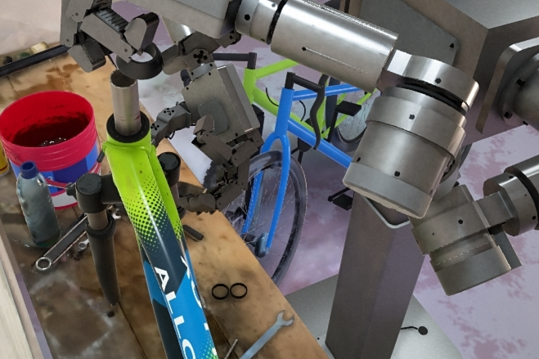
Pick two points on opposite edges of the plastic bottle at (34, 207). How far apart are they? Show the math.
Actual size: about 5.9 cm
Edge pixels: (23, 211), (52, 202)
Size in the image = sqrt((52 - 23)^2 + (211 - 202)^2) = 30 px
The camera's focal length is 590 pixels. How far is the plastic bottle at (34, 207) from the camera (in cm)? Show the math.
Distance = focal length * actual size / size in the image = 590 * 5.9 / 30 = 116.0 cm
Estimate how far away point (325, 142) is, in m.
2.160
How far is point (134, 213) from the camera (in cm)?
64.6
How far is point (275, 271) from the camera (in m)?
2.311
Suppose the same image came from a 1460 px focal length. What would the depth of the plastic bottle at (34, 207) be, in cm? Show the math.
Distance = focal length * actual size / size in the image = 1460 * 5.9 / 30 = 287.1 cm
